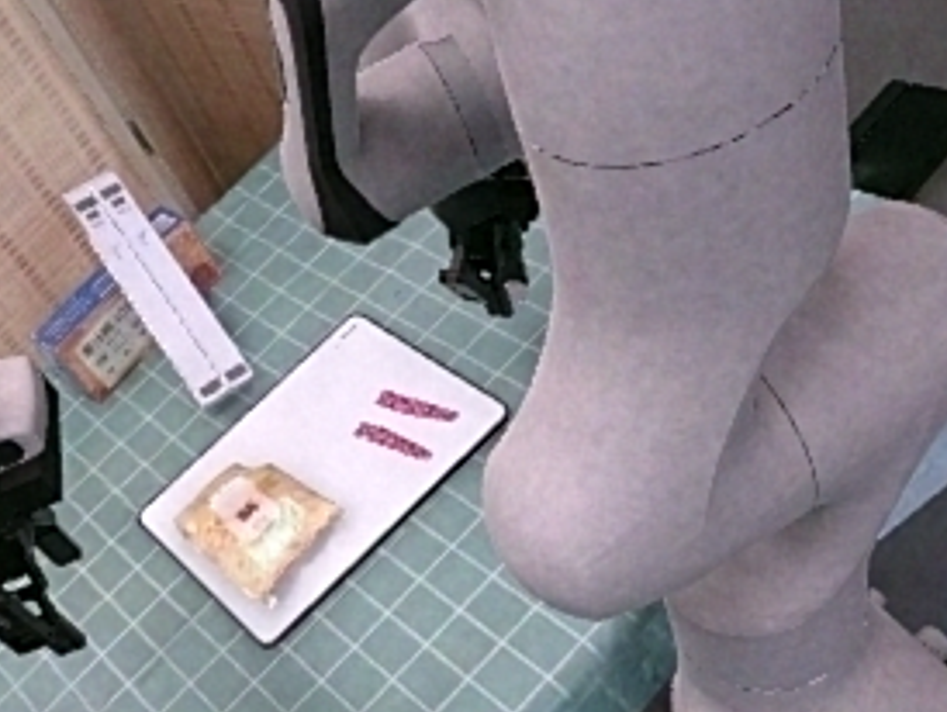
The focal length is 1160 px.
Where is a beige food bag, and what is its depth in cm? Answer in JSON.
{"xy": [229, 509], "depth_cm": 102.8}
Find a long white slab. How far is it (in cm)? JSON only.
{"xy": [160, 285], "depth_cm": 115.9}
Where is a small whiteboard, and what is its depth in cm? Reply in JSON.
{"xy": [371, 485], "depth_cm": 102.2}
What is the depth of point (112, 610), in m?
1.060
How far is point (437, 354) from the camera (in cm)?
108.8
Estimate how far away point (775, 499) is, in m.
0.499
